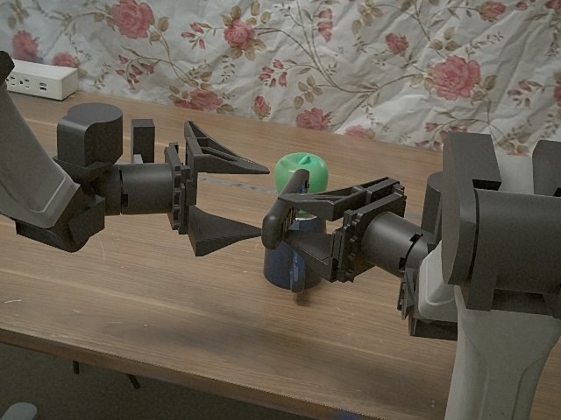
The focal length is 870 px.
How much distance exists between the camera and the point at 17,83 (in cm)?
167.2

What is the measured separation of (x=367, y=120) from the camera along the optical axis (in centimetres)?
161.1

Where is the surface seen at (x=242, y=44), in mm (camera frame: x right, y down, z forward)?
(-69, -301, 1570)

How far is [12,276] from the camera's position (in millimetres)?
1147

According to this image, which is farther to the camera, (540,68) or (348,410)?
(540,68)

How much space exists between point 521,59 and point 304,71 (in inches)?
14.94

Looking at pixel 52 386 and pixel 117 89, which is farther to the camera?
pixel 52 386

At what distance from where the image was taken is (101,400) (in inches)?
86.81

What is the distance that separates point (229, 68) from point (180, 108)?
14.2cm

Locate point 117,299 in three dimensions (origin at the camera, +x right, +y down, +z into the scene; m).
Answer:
(-0.211, 0.116, 1.117)

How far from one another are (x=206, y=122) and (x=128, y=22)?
23.1 cm

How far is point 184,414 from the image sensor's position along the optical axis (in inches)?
85.92

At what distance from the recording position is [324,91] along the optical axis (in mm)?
1589

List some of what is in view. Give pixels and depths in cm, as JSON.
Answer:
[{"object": "black tv remote", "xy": [271, 221], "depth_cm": 88.6}, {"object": "white power socket box", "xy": [18, 82], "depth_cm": 167.0}]

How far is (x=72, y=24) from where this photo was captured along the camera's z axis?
1.647 metres

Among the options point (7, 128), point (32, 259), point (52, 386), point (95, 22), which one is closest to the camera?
point (7, 128)

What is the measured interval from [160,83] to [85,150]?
2.638 feet

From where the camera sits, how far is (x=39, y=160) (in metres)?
0.808
